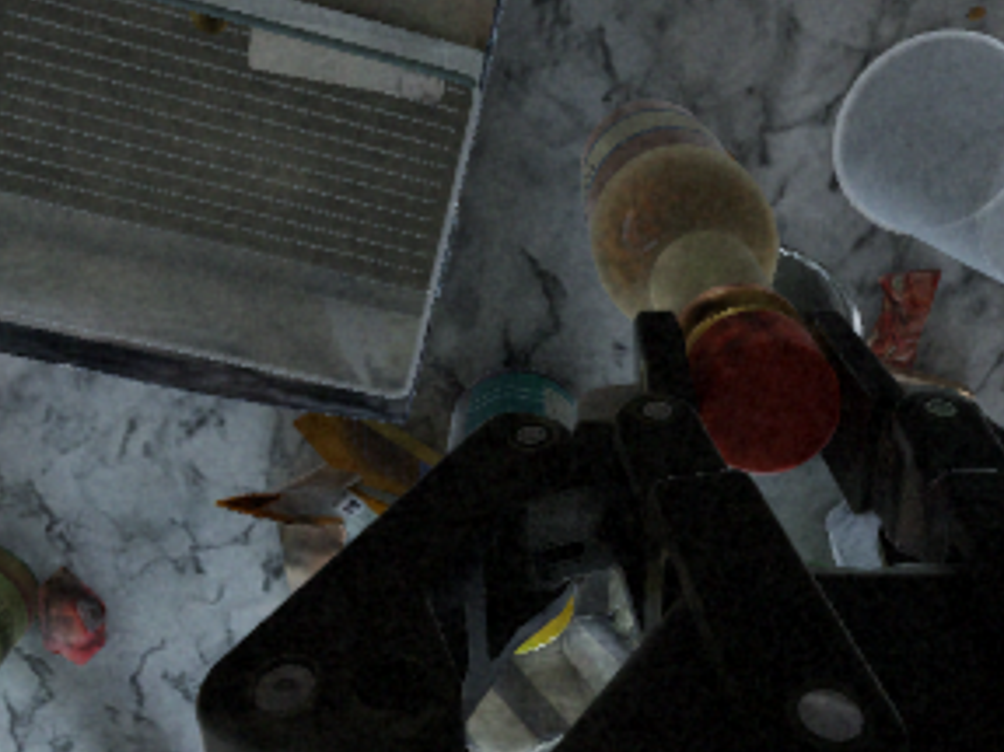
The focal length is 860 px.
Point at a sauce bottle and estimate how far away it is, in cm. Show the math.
Location: (718, 222)
Opposite edges: (591, 247), (767, 199)
Apparent size = sqrt((767 - 591)**2 + (247 - 199)**2) = 182 px
Real size ~ 4.4 cm
Depth = focal length * real size / apparent size = 860 * 4.4 / 182 = 20.8 cm
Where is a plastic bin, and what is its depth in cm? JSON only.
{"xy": [292, 218], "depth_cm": 48.0}
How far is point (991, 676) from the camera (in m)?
0.080
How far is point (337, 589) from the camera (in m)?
0.088
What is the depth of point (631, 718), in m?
0.076
